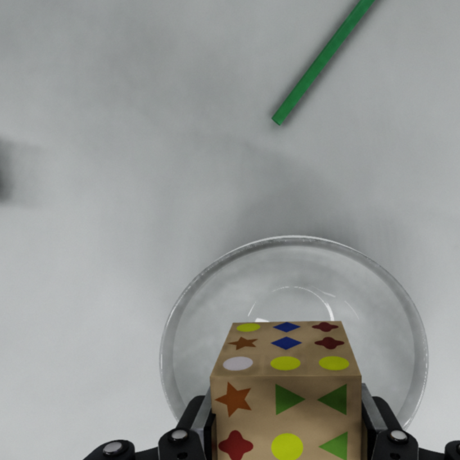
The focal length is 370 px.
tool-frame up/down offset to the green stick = Up 22.0 cm
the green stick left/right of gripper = Right
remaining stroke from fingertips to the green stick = 10.3 cm
